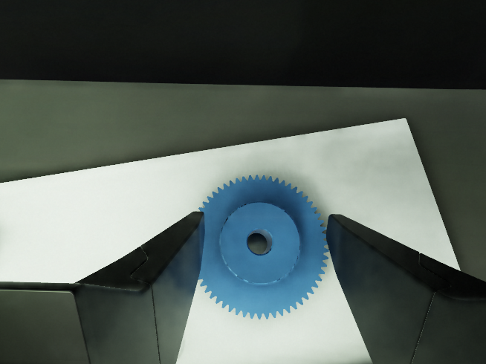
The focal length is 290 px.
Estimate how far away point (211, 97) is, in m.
0.167
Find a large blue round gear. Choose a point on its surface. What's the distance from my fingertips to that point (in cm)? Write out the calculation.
Where the fingertips would meet: at (265, 226), depth ≈ 11.0 cm
Large blue round gear: at (223, 266), depth ≈ 12.7 cm
Forward = object depth - fingertip depth = 12.7 - 11.0 = 1.7 cm
Right of the fingertips ≈ -1.6 cm
Down from the fingertips ≈ 2.0 cm
Distance = √(forward² + right² + down²) = √(1.7² + (-1.6)² + 2.0²) = 3.1 cm
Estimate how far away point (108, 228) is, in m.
0.142
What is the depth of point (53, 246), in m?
0.140
